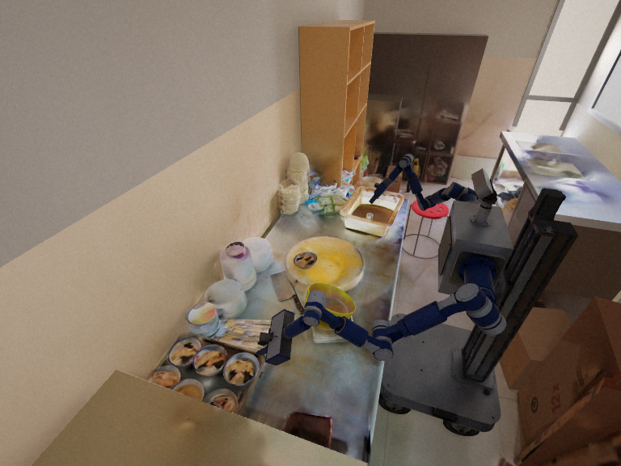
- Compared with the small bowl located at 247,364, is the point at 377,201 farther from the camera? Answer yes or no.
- Yes.
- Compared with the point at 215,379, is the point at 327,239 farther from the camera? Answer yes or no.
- Yes.
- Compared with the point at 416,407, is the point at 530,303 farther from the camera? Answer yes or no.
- No.
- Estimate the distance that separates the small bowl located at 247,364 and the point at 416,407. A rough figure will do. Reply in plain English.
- The Euclidean distance from the small bowl located at 247,364 to the point at 416,407 measures 0.9 metres.
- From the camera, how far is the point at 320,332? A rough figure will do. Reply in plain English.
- From the viewpoint of this photo, the point at 320,332 is 1.3 metres away.
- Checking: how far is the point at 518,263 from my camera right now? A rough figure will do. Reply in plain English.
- The z-distance from the camera to the point at 518,263 is 1.2 metres.
